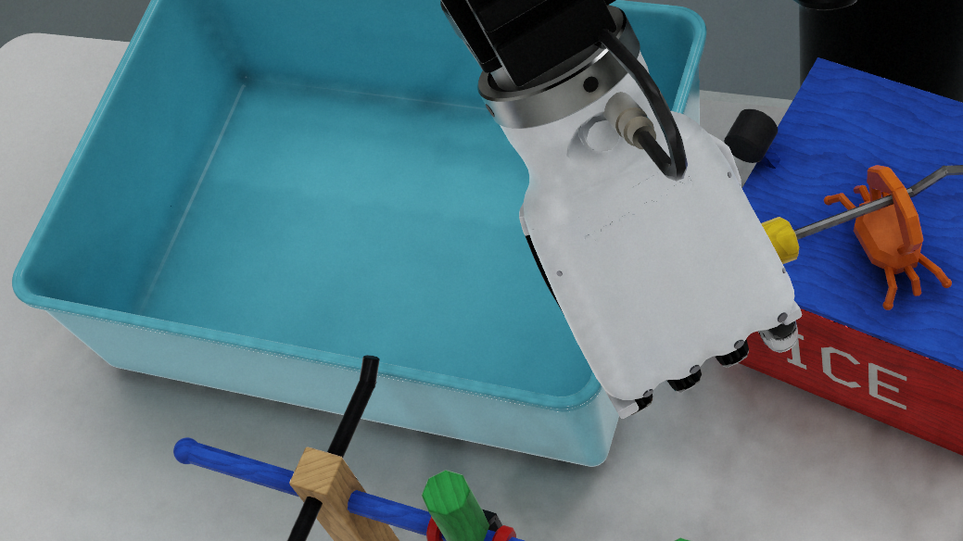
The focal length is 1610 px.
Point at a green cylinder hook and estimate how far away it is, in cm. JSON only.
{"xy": [472, 524], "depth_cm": 55.8}
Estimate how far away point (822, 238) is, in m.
0.74
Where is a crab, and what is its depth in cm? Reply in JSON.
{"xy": [898, 240], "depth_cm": 70.3}
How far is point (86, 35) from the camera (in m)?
2.07
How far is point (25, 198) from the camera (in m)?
0.97
